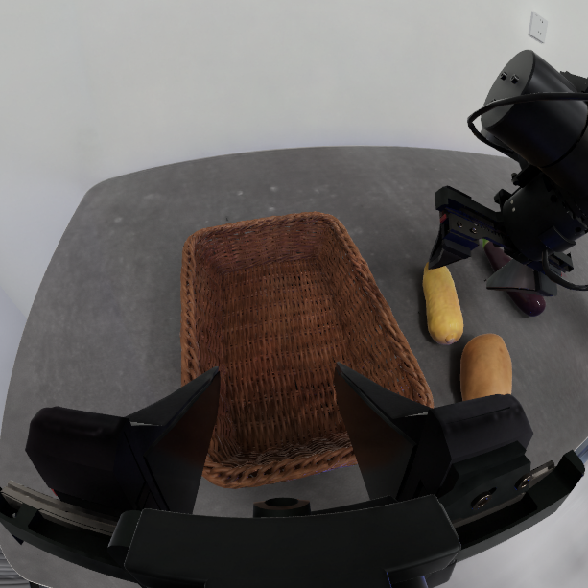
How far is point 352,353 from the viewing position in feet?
0.97

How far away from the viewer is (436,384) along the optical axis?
288mm

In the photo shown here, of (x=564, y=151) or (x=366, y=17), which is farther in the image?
(x=366, y=17)

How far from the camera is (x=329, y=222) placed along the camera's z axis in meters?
0.36

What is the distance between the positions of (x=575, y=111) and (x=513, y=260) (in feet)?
0.62

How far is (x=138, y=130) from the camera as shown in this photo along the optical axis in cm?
54.1

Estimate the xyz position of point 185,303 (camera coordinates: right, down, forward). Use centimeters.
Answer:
(-10.4, 0.9, 27.5)

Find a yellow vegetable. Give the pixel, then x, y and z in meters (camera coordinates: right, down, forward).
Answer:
(441, 306), at (0.165, 0.014, 0.306)

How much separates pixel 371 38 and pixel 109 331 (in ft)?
2.51

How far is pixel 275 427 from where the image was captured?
0.25 meters

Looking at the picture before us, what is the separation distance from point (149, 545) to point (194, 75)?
2.298 feet

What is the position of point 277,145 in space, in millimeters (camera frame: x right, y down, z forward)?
(-39, -359, 661)

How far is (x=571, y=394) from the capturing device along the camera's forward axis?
26.2 centimetres

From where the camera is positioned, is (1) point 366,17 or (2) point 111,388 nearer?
(2) point 111,388

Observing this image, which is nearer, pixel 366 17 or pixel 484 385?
pixel 484 385

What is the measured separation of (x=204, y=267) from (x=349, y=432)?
279mm

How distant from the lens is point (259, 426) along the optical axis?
0.25m

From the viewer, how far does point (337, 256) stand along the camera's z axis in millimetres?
351
